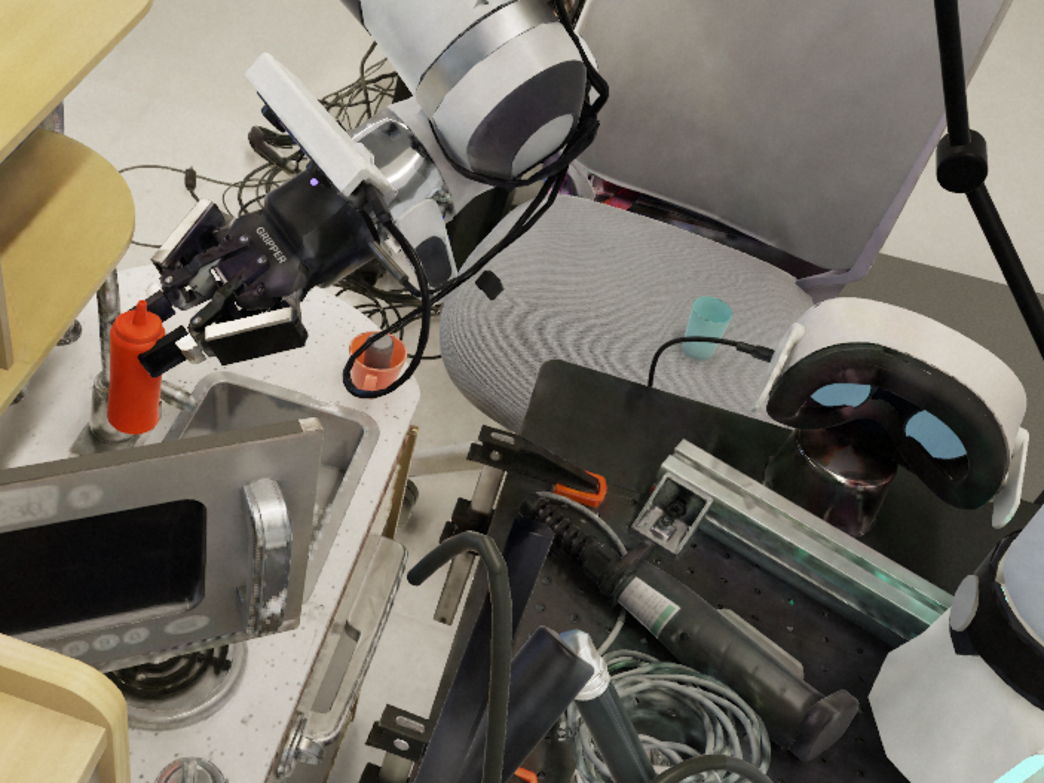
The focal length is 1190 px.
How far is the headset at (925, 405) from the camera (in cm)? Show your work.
Actual size ≈ 19.1 cm
Endpoints: (782, 337), (1026, 453)
Size in pixels = √((1026 - 782)² + (453 - 337)²) = 270 px
Distance from the camera = focal length × actual size / size in pixels = 1190 × 19.1 / 270 = 84.2 cm
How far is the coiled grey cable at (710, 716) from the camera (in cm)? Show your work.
Actual size ≈ 11.6 cm
Endpoints: (613, 651), (770, 756)
Size in pixels = √((770 - 613)² + (756 - 651)²) = 189 px
Distance from the camera = focal length × actual size / size in pixels = 1190 × 11.6 / 189 = 73.0 cm
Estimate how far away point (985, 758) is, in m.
0.69
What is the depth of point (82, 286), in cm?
88.4
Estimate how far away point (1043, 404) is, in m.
2.19
